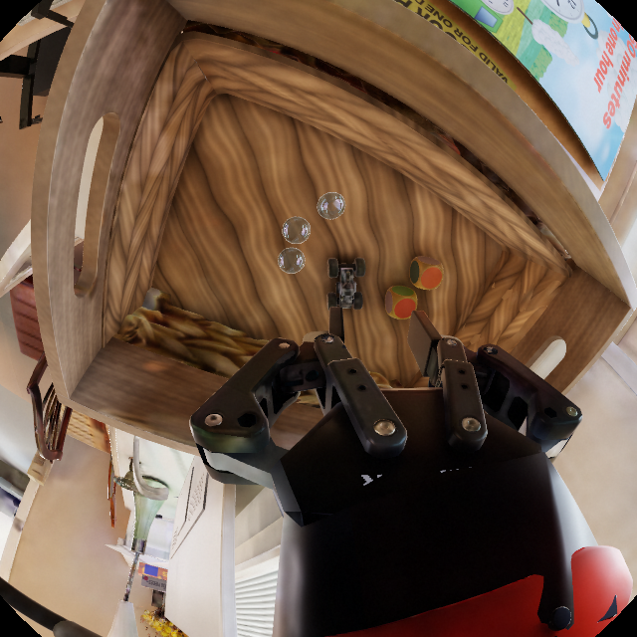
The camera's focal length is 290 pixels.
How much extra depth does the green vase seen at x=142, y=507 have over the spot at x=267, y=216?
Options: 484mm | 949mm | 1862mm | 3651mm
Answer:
484mm
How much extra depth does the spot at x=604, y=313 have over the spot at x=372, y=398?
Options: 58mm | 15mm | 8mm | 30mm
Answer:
30mm
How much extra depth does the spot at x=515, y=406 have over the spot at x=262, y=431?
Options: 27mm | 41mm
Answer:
27mm
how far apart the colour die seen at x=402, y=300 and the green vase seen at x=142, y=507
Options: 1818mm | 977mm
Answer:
977mm
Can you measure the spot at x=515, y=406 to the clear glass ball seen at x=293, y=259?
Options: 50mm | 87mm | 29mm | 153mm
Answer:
153mm
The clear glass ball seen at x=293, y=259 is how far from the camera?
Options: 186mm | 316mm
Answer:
186mm
